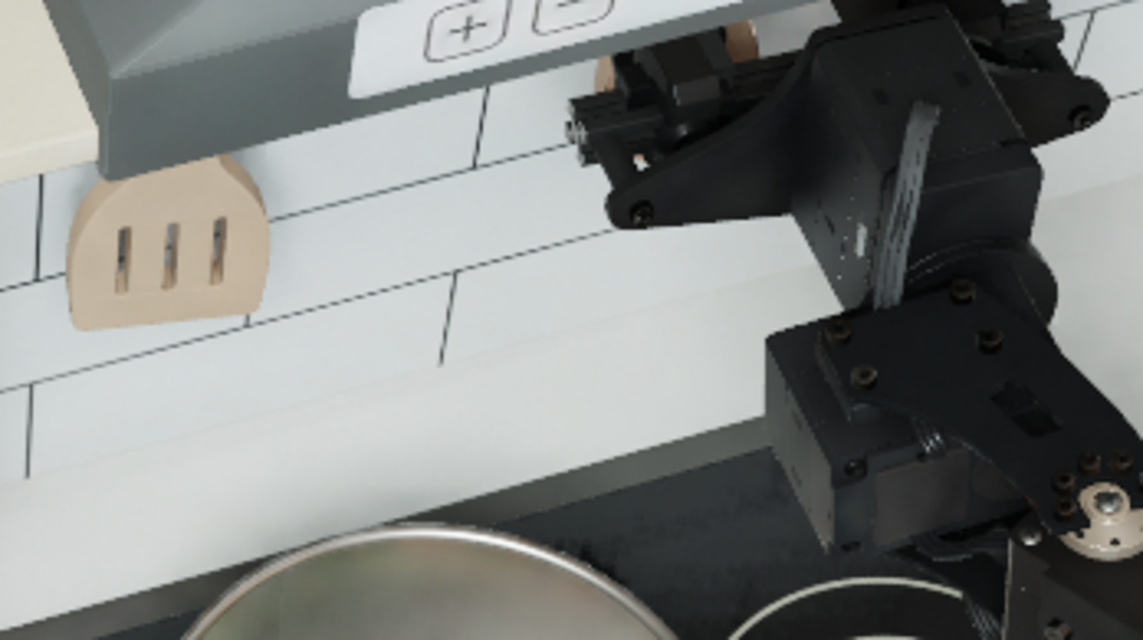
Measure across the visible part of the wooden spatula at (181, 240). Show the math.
Actual span ≈ 4.1 cm
Endpoints: (65, 252), (269, 231)
Span in pixels = √((269 − 65)² + (252 − 231)²) = 205 px
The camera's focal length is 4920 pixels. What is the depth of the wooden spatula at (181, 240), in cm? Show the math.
Distance from the camera = focal length × actual span / span in pixels = 4920 × 4.1 / 205 = 98.4 cm
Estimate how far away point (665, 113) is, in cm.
92.8
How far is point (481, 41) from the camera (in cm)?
81.5
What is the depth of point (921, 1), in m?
0.941
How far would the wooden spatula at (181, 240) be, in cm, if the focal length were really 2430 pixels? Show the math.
Distance from the camera = focal length × actual span / span in pixels = 2430 × 4.1 / 205 = 48.6 cm
